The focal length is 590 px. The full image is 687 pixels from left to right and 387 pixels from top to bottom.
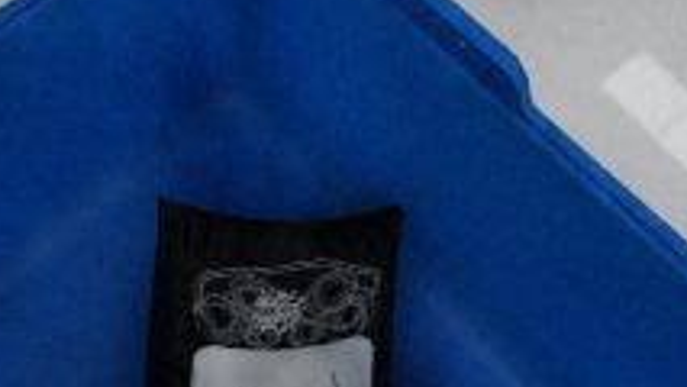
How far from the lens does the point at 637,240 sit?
17.1 cm

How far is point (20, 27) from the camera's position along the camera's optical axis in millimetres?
168

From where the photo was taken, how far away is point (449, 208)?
20.6 centimetres

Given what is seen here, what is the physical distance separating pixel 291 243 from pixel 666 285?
0.349 feet

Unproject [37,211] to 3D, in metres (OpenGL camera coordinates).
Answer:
(-0.113, -0.007, -0.203)

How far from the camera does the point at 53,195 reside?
205 millimetres

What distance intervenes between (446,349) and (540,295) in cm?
4.0

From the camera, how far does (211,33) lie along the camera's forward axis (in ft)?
0.73

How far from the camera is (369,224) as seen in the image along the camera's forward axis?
0.689ft

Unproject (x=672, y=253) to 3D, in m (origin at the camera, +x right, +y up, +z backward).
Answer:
(0.085, -0.017, -0.170)

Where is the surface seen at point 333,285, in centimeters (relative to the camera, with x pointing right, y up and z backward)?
(-0.4, -3.1, -19.2)

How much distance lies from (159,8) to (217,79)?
0.132ft

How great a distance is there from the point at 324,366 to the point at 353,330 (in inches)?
0.60

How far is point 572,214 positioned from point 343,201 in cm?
8.3

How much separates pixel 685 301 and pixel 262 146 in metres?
0.15

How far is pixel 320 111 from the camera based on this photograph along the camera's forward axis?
0.22 metres

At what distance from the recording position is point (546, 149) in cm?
17.6

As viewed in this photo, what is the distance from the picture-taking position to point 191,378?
174 millimetres
